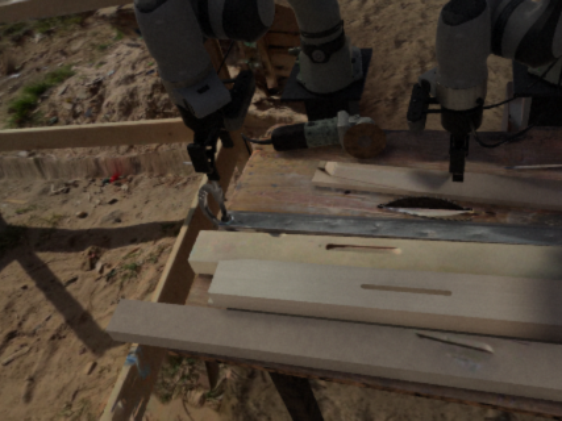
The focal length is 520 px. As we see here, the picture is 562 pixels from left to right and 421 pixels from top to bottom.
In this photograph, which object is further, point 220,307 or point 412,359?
point 220,307

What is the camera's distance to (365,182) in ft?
3.823

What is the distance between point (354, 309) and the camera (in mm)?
893

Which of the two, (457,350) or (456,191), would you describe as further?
(456,191)

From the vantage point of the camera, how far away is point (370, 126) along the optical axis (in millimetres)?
1182

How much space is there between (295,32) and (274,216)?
190.5 cm

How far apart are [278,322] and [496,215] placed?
491mm

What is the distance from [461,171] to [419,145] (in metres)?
0.240

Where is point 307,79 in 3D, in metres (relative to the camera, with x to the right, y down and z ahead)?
(0.073, -0.362, 1.439)

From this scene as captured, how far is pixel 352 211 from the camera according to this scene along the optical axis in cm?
113.9

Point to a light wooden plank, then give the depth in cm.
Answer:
[382, 291], 89.2 cm

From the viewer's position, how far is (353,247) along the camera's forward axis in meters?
1.012

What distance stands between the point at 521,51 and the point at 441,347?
1.643 feet

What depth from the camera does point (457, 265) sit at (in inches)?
36.97

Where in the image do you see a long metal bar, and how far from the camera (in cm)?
(552, 236), 98.7 cm

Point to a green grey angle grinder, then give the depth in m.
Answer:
(363, 130), 1.191 m

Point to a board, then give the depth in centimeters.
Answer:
(298, 344), 90.4 centimeters

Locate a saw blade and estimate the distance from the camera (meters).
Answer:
(428, 204), 1.090 meters

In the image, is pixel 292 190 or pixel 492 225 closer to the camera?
pixel 492 225

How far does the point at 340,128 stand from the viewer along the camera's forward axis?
122.7cm

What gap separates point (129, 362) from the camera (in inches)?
57.13

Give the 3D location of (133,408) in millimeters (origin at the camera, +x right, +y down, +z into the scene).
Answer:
(-412, 553, 1441)
